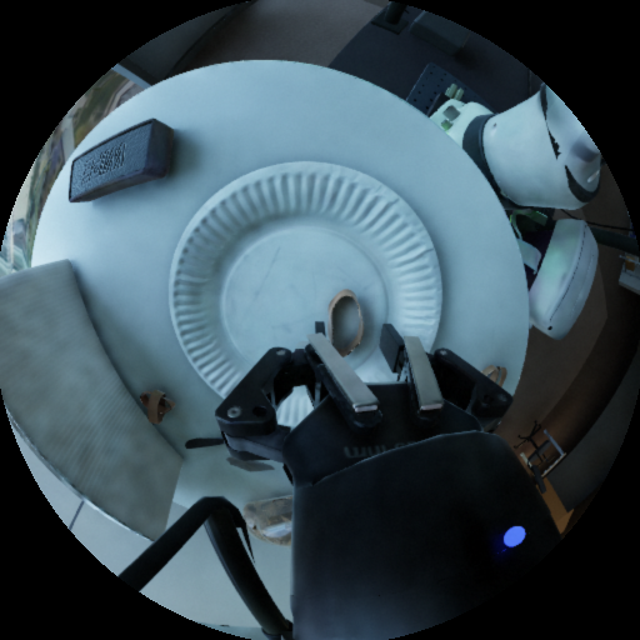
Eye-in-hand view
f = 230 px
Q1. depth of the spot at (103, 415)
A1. 15.9 centimetres.

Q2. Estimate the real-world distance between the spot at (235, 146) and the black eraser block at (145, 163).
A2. 7.0 centimetres.

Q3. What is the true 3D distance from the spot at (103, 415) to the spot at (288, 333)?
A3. 25.1 centimetres.

